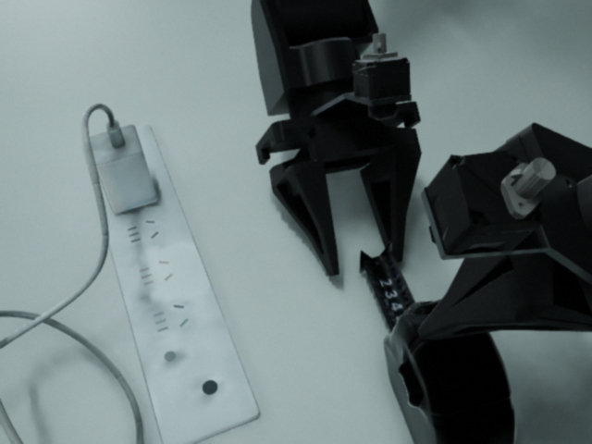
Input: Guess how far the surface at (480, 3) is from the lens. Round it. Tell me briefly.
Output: It's roughly 27 inches from the lens.
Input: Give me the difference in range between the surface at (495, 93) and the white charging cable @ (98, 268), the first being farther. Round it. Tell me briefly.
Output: Something like 7 inches.
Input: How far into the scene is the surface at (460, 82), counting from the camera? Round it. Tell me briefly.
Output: I'd estimate 24 inches.
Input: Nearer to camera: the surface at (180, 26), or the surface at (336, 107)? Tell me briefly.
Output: The surface at (336, 107) is closer.
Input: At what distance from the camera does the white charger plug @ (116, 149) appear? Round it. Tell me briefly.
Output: 19 inches from the camera.
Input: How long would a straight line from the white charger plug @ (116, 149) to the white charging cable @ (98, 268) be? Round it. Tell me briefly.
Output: My estimate is 4 inches.
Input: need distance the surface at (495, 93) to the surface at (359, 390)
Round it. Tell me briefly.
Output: The distance is about 12 inches.
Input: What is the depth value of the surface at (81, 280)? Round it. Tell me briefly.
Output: 19 inches, roughly.
